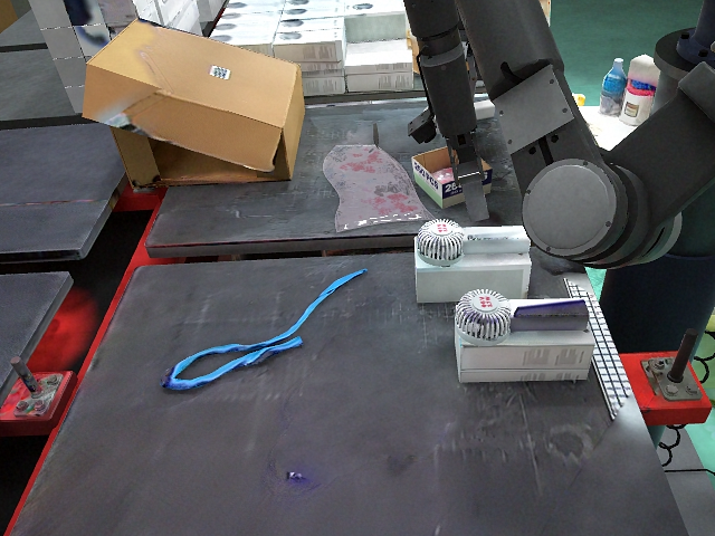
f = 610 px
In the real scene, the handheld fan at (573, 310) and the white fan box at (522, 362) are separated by 7.9 cm, point to point.
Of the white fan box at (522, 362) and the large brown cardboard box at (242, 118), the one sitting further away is the large brown cardboard box.
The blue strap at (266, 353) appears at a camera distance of 74.6 cm.
